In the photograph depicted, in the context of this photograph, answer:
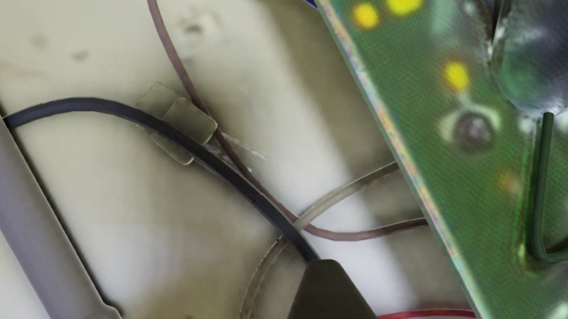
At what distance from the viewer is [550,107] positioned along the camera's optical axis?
0.11 metres

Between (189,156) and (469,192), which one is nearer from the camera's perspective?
(469,192)

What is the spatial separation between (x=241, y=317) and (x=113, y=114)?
50 mm

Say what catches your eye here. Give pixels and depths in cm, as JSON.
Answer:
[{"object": "grey wire", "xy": [344, 193], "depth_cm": 15.2}, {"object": "purplish wire", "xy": [157, 18], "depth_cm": 15.8}, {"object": "grey multimeter probe", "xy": [60, 277], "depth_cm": 14.5}]

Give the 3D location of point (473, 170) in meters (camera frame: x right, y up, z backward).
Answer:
(0.028, -0.002, -0.108)

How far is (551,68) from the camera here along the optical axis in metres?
0.11

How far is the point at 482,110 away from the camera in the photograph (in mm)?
110

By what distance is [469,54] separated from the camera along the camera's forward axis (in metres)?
0.11

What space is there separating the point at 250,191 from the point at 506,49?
0.06 meters

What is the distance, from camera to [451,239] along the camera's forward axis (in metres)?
0.11

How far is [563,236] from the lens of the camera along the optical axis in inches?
4.32

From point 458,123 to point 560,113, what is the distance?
0.055 ft

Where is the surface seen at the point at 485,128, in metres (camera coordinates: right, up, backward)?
(0.030, 0.005, -0.110)

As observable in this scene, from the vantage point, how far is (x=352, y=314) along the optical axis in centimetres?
9.4

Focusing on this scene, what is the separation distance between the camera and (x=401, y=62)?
0.11 metres

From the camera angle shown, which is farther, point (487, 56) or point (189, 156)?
point (189, 156)

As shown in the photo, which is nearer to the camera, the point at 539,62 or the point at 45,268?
the point at 539,62
